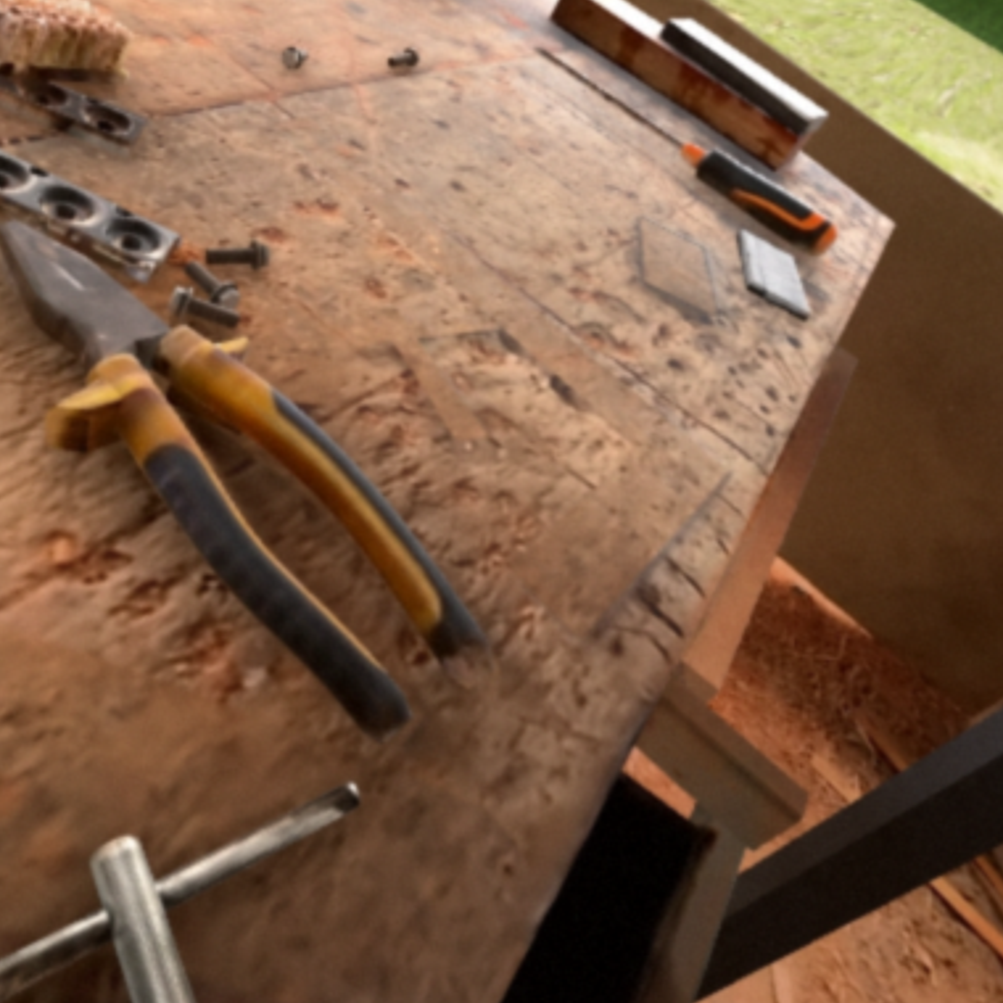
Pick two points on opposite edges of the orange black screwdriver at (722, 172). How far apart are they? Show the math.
True span: about 29.2 cm
Opposite edges: (533, 47), (831, 245)
Span in the image = sqrt((831 - 533)^2 + (245 - 47)^2) = 358 px
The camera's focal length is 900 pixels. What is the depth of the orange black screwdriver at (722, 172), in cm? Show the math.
Distance from the camera = focal length * true span / span in the image = 900 * 29.2 / 358 = 73.4 cm
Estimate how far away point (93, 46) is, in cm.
42.5
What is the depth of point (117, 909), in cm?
19.0
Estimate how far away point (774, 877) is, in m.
0.631
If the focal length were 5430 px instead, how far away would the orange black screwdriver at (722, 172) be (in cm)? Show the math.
Distance from the camera = focal length * true span / span in the image = 5430 * 29.2 / 358 = 442.9 cm
